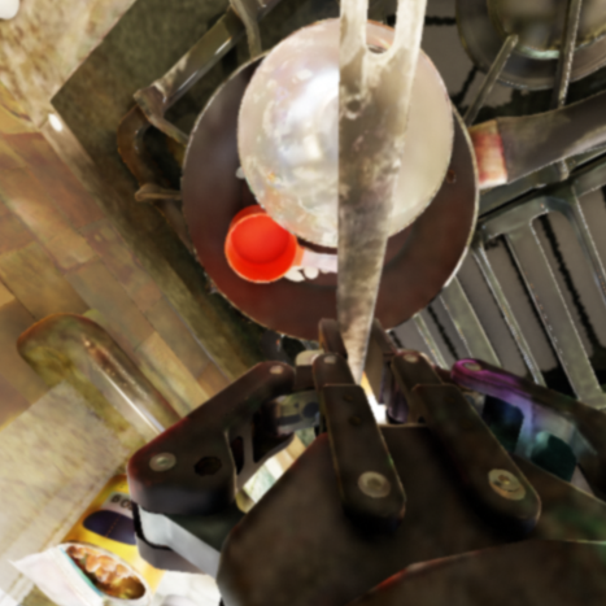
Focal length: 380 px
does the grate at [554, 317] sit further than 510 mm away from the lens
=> no
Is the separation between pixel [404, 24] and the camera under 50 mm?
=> no
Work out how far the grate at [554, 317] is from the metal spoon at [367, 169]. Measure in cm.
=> 28.5 cm
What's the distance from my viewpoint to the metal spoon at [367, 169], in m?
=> 0.124 m
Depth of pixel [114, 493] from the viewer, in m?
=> 0.300 m
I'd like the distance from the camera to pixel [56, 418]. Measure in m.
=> 0.307 m
